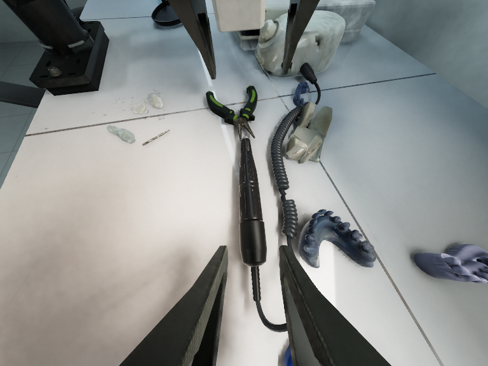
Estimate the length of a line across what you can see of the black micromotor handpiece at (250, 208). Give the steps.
True size: about 17.1 cm
Opposite edges: (245, 135), (257, 301)
Size in pixels = sqrt((257 - 245)^2 + (301 - 135)^2) = 166 px
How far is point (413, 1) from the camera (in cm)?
31.5
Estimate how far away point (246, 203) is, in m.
0.140
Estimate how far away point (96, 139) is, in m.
0.194
